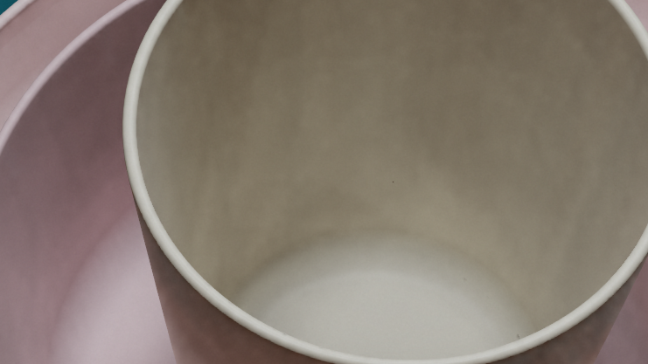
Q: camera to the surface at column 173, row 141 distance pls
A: 499 mm
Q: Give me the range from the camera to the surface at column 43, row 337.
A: 539 mm
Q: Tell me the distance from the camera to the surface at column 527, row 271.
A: 540 mm
